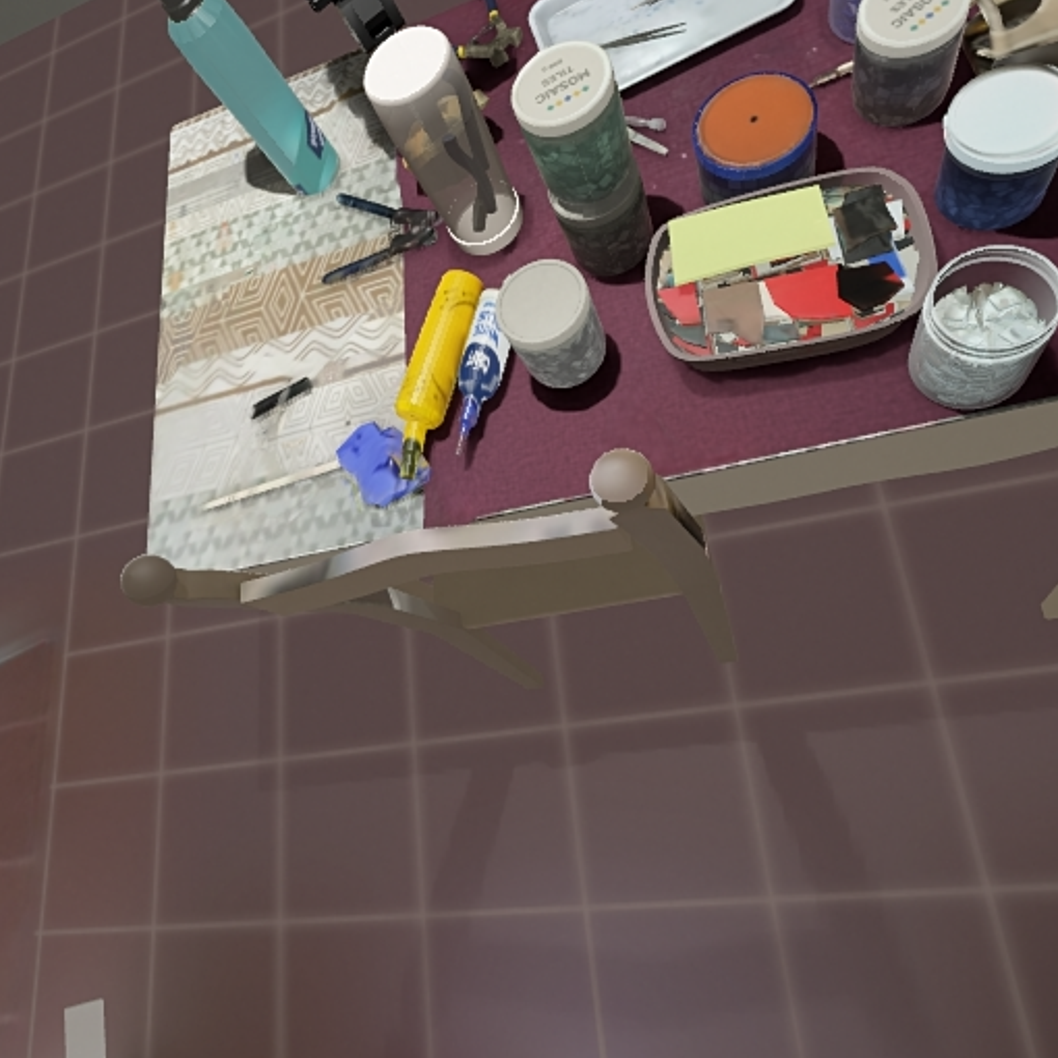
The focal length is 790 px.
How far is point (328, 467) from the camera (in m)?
1.004
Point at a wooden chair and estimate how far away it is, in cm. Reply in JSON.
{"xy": [637, 563], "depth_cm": 113.5}
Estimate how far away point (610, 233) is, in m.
0.870
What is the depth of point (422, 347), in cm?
94.1
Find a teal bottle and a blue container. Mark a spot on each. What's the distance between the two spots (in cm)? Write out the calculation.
Teal bottle: pixel (200, 17), depth ≈ 91.0 cm
Blue container: pixel (745, 117), depth ≈ 83.8 cm
Gap in the image plane ≈ 62.6 cm
Depth gap = 91.0 − 83.8 = 7.2 cm
Distance = √(gap in the image plane² + depth gap²) = √(62.6² + 7.2²) = 63.0 cm
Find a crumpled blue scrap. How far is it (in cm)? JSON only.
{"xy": [380, 451], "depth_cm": 97.0}
